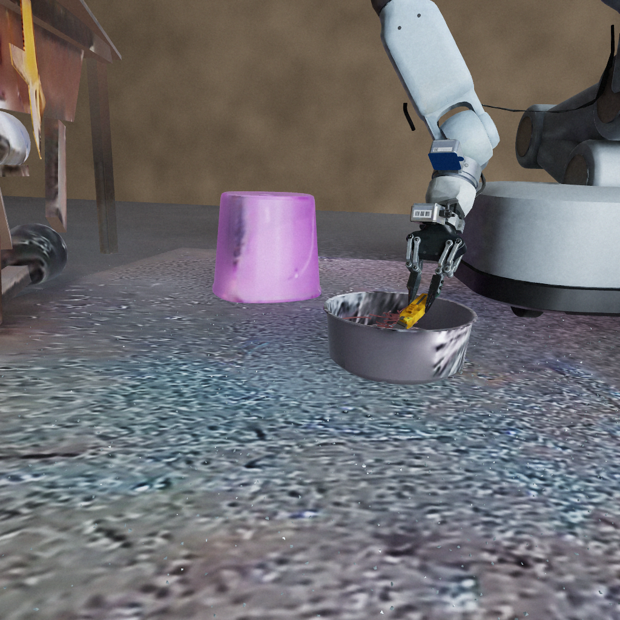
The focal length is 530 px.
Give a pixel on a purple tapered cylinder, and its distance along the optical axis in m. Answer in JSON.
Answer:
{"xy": [281, 249], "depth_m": 1.152}

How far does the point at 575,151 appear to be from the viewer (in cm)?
106.8

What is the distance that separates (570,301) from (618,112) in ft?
1.098

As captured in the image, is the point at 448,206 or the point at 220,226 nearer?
the point at 448,206

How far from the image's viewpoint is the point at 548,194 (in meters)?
0.944

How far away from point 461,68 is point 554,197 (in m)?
0.285

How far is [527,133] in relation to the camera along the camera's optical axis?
51.62 inches

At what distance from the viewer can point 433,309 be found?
2.902ft

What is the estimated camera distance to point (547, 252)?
93.0 cm

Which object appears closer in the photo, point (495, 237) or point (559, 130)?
point (495, 237)

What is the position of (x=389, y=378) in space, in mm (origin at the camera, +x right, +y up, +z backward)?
(109, -94, -724)

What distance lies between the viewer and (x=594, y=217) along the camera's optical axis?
899mm

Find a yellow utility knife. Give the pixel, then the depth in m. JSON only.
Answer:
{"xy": [416, 313], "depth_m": 0.776}

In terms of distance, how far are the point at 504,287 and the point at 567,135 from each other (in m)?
0.418

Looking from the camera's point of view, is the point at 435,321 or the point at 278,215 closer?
the point at 435,321

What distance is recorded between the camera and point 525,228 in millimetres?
943

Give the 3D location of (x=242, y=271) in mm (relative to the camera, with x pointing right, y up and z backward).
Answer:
(-147, 84, -1147)

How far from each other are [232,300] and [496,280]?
0.547 meters

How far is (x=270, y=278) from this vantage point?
3.788 feet
